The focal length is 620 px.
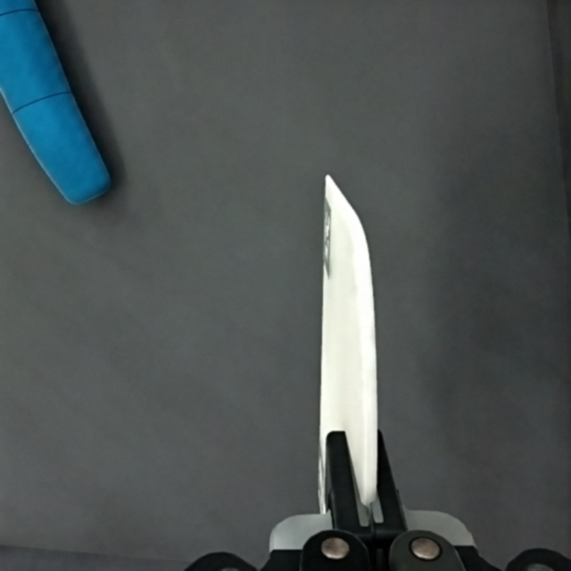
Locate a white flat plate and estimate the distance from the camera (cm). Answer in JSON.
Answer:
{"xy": [338, 363], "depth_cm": 16.0}

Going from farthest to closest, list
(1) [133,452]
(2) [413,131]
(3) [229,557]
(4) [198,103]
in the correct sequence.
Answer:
1. (1) [133,452]
2. (4) [198,103]
3. (2) [413,131]
4. (3) [229,557]

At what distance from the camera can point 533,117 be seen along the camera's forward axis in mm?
207

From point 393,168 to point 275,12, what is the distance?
7.0cm

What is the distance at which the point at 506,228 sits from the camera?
8.78 inches

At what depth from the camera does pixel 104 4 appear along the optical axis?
24.5 centimetres

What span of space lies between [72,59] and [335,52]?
11.3cm

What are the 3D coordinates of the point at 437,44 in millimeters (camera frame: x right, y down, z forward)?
(51, -81, 209)

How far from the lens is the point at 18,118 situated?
254 mm

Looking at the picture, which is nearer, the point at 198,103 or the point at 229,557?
the point at 229,557

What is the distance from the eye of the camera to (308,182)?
242mm

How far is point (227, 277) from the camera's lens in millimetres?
270

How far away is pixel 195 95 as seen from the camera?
9.66 inches

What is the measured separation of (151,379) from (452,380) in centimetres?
14.5

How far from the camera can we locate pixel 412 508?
0.280 m

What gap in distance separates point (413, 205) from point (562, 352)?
0.078m

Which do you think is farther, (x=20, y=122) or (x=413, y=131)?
(x=20, y=122)

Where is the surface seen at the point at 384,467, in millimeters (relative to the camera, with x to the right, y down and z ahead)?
(21, 39, 134)
